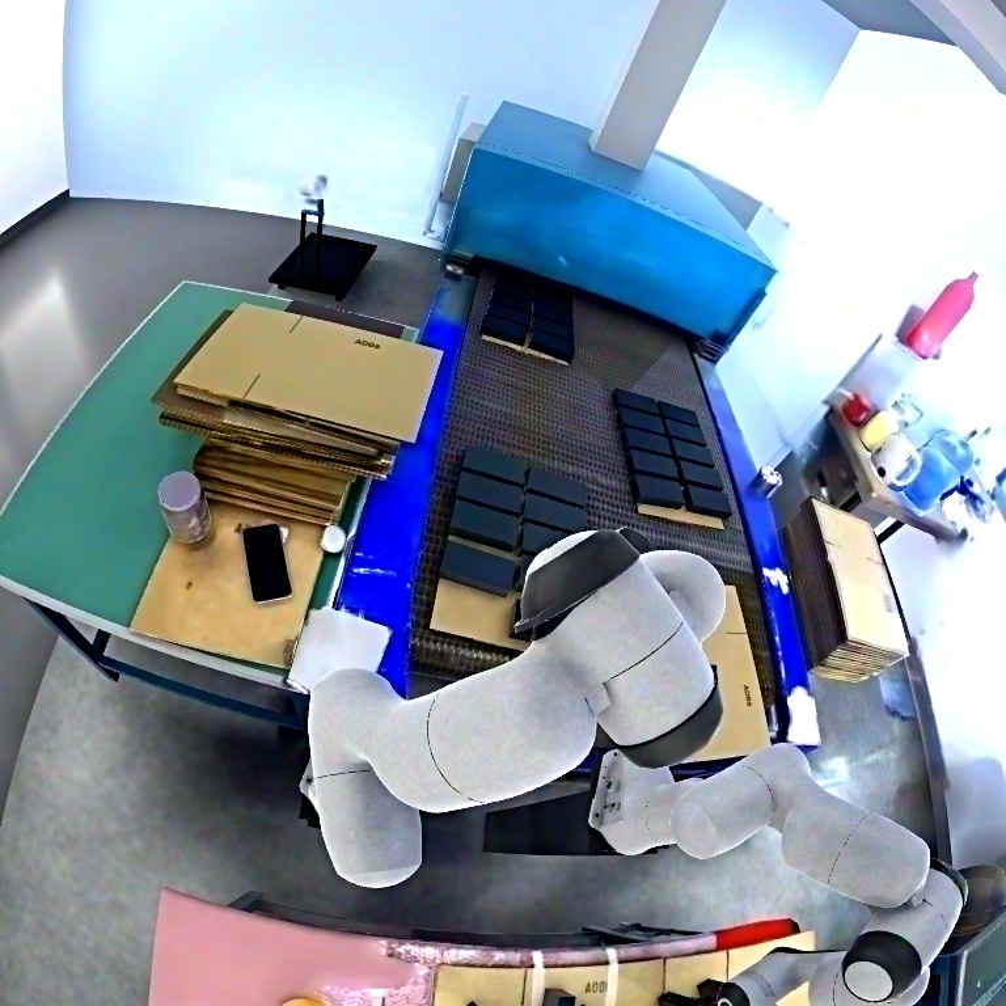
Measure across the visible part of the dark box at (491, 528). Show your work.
True size ≈ 15.5 cm
Edge pixels: (450, 516), (517, 536)
Size in the image = √((517 − 450)² + (536 − 516)²) = 70 px
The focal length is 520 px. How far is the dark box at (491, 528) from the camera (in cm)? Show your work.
Depth = focal length × true size / size in the image = 520 × 15.5 / 70 = 115.1 cm
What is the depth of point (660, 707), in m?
0.358
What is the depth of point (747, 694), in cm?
111.2
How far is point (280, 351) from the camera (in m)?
0.960
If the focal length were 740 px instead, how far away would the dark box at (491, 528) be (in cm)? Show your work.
Depth = focal length × true size / size in the image = 740 × 15.5 / 70 = 163.9 cm
